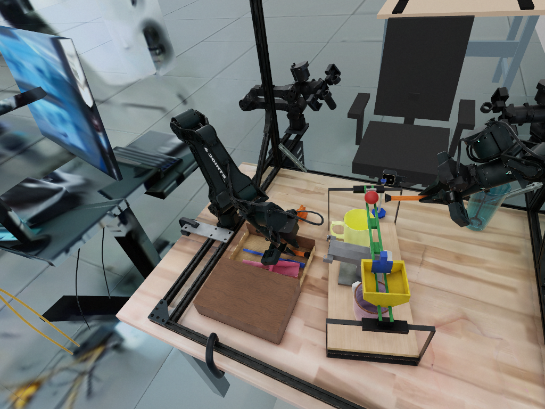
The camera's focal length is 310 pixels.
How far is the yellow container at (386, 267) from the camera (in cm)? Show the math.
Actual size: about 8.5 cm
Edge pixels: (360, 268), (405, 267)
Size in pixels = sqrt((405 - 360)^2 + (268 - 267)^2) = 45 px
Distance from the camera = focal length * actual size / size in pixels = 310 * 8.5 / 45 = 58.6 cm
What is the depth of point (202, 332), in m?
0.826
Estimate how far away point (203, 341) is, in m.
0.789
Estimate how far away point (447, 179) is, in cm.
67.1
